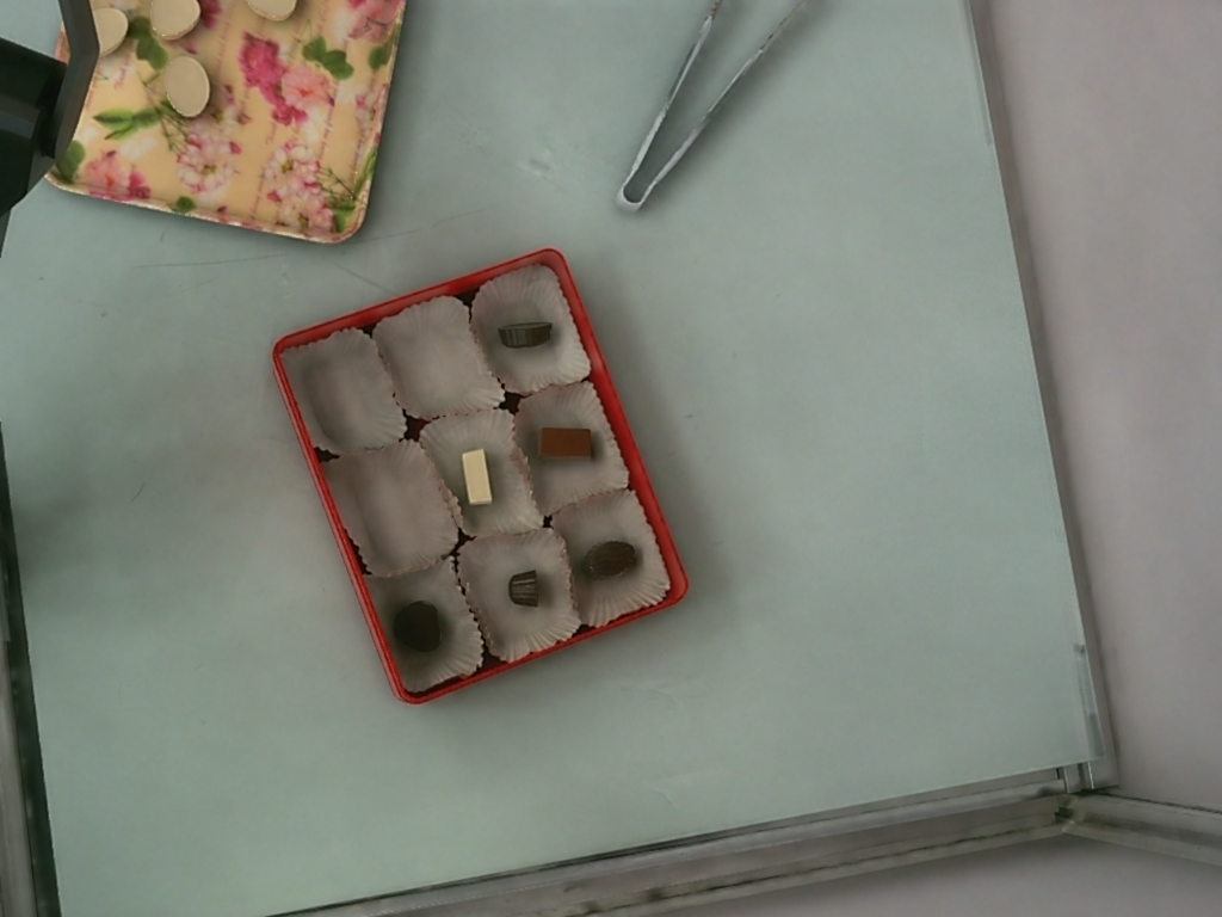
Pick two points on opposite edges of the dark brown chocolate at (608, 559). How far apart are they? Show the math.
Actual size ~ 3.2 cm
Edges: (583, 559), (632, 559)
Size in the image = 632 - 583 = 49 px
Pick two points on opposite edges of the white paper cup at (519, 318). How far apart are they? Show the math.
Actual size ~ 8.3 cm
Edges: (503, 274), (546, 391)
Size in the image = sqrt((546 - 503)**2 + (391 - 274)**2) = 125 px
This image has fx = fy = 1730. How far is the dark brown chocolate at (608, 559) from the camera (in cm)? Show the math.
Depth = focal length * actual size / size in the image = 1730 * 3.2 / 49 = 113.0 cm
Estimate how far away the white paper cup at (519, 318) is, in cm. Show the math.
Depth = focal length * actual size / size in the image = 1730 * 8.3 / 125 = 114.9 cm
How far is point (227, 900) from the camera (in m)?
1.10
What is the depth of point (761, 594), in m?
1.19
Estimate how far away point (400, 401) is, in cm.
114.3
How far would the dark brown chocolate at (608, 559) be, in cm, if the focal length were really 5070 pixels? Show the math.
Depth = focal length * actual size / size in the image = 5070 * 3.2 / 49 = 331.1 cm
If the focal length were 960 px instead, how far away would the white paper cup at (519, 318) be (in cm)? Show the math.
Depth = focal length * actual size / size in the image = 960 * 8.3 / 125 = 63.7 cm
